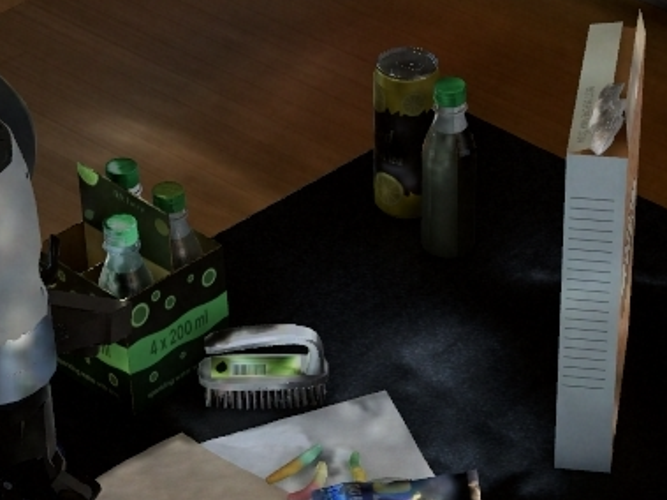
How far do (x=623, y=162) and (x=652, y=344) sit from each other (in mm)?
335

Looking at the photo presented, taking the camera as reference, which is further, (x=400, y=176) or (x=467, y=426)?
(x=400, y=176)

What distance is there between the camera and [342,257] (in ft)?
6.951

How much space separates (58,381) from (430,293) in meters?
0.330

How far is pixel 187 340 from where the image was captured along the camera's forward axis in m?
1.951

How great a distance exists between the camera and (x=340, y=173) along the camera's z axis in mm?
2233

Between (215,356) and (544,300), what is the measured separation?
30.0 cm

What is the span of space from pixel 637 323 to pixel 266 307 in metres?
0.317

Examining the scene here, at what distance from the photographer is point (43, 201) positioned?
11.675 ft

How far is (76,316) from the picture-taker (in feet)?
5.186

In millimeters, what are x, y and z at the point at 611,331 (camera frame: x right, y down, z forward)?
(208, 61, 1791)

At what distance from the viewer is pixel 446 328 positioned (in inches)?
79.88

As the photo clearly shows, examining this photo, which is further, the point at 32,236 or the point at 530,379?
the point at 530,379

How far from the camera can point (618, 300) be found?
177.4 centimetres

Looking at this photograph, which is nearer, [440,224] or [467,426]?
[467,426]

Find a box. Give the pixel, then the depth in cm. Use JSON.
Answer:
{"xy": [615, 92], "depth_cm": 175.7}

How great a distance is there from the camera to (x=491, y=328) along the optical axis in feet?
6.652

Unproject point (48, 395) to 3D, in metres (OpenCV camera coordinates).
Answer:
(-0.183, 0.093, 1.551)

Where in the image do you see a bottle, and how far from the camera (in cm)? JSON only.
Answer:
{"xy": [458, 219], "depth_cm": 209.0}
